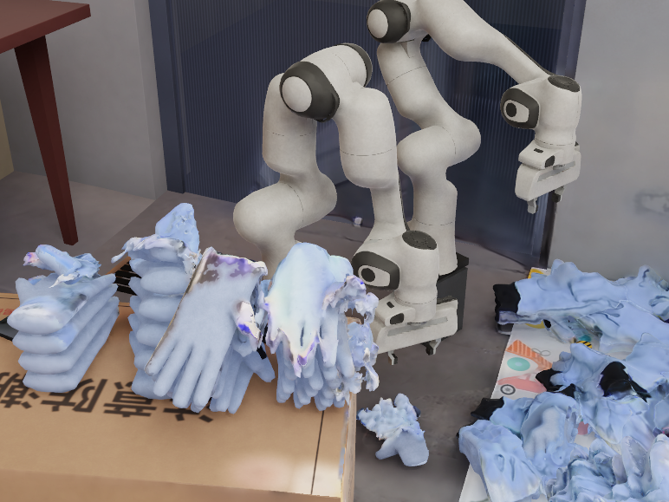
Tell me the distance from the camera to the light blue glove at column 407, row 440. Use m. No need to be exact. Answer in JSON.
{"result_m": 2.0}
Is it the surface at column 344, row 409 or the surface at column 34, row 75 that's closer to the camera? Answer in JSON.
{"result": "surface at column 344, row 409"}
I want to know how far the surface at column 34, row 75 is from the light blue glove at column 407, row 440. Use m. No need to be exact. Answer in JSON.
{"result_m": 1.5}
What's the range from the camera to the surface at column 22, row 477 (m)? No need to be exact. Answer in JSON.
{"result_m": 1.3}
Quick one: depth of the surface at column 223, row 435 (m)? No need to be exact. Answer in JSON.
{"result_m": 1.4}
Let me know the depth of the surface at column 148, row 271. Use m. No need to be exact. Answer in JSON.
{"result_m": 1.4}
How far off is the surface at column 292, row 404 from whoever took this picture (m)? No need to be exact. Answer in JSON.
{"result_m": 1.4}
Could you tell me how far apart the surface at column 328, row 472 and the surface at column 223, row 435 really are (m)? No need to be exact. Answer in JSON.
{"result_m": 0.2}
